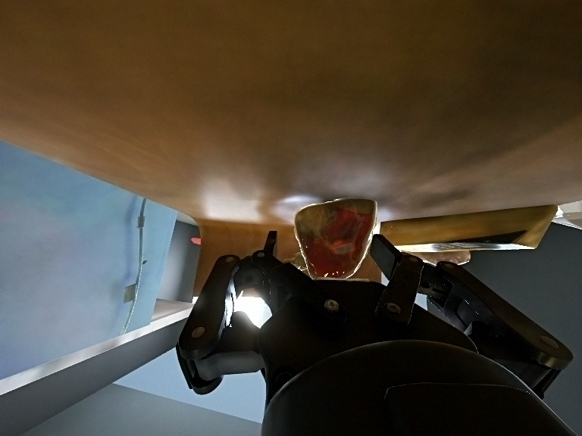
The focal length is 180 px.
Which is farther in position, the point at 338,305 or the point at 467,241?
the point at 467,241

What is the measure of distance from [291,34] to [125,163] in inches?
4.31

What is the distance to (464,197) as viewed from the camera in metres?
0.110

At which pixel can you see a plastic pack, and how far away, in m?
(348, 239), 0.134 m

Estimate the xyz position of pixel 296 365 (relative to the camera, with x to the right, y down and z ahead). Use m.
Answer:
(0.002, 0.049, 0.059)

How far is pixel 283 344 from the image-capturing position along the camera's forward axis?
6.5cm

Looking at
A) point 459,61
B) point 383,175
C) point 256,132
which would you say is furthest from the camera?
point 383,175

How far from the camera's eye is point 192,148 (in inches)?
3.06

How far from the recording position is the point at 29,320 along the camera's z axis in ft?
1.075

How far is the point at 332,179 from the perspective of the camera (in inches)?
4.10

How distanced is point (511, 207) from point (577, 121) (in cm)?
9.1

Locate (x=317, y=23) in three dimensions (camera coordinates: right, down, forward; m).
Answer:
(0.005, -0.039, 0.035)

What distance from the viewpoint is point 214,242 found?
325 mm

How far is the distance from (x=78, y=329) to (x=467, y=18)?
687 mm

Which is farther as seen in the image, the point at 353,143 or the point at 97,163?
the point at 97,163

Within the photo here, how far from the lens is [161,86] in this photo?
49 millimetres

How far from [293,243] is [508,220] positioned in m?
0.257

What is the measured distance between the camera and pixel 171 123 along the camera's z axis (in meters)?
0.062
